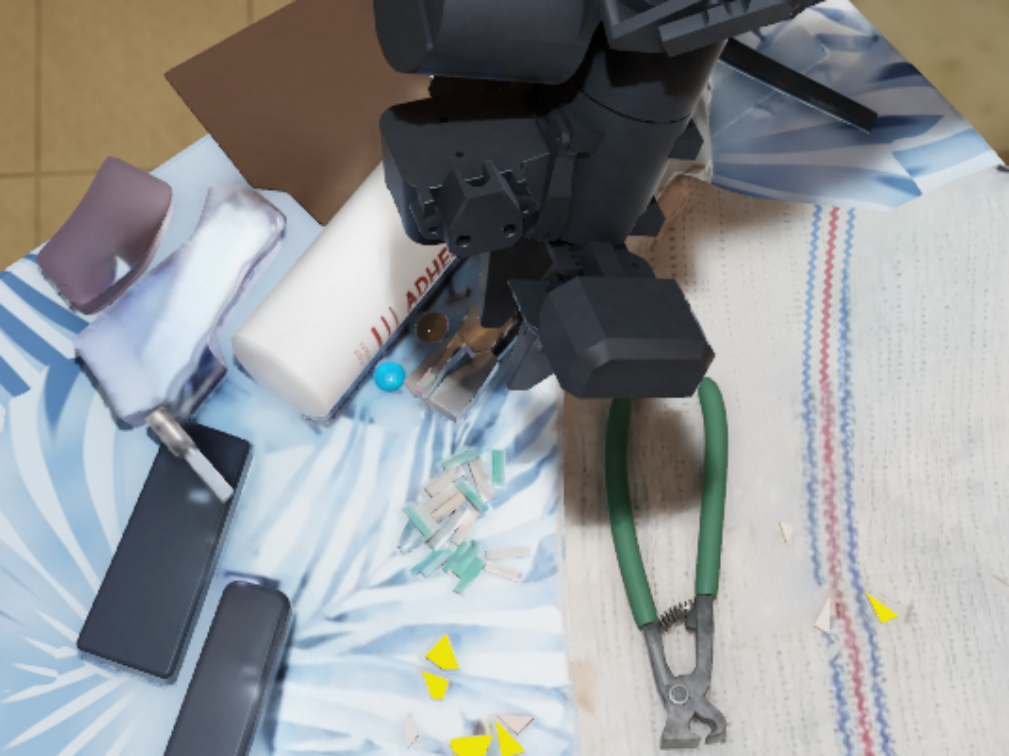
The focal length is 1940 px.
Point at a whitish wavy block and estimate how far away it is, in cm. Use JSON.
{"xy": [212, 276], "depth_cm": 97.1}
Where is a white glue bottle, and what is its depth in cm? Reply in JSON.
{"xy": [332, 310], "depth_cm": 95.2}
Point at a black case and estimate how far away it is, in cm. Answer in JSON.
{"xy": [246, 645], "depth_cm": 93.7}
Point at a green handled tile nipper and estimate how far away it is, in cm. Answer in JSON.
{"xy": [681, 696], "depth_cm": 94.8}
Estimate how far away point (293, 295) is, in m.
0.953
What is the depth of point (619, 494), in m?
0.979
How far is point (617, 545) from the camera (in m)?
0.973
